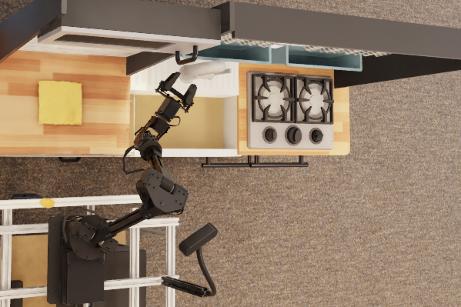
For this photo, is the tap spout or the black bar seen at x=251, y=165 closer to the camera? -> tap spout
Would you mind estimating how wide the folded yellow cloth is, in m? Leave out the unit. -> 0.10
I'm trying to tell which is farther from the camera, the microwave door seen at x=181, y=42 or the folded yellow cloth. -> folded yellow cloth
